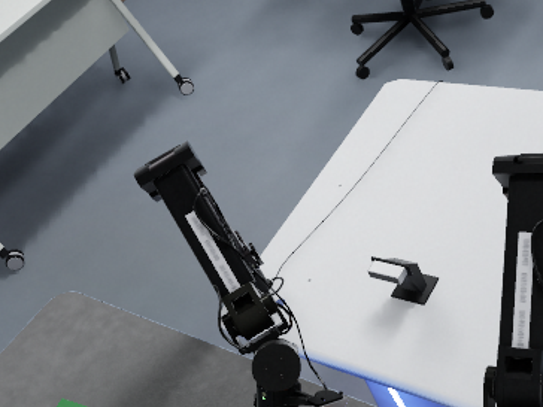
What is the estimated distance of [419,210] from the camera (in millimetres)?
1419

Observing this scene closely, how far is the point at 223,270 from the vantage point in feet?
3.406

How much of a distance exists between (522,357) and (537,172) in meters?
0.196

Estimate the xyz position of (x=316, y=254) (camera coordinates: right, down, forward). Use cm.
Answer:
(8.6, 9.6, 144.2)

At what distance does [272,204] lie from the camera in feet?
9.245

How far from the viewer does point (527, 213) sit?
79.1cm

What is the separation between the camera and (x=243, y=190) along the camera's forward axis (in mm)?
2944

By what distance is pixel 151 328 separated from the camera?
1.473m

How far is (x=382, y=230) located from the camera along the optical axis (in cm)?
142.0

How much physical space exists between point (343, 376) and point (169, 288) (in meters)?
0.801

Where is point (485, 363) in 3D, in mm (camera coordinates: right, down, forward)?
(327, 245, 1141)

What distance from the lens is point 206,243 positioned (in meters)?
1.045

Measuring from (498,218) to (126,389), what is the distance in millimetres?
731

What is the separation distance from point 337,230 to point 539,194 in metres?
0.696

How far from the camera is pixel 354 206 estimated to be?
1495 millimetres

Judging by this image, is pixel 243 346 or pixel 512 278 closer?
pixel 512 278

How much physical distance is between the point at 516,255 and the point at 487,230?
0.552 m

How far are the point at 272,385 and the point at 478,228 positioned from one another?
555mm

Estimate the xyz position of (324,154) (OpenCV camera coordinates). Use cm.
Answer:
(20.3, -18.8, 292.4)
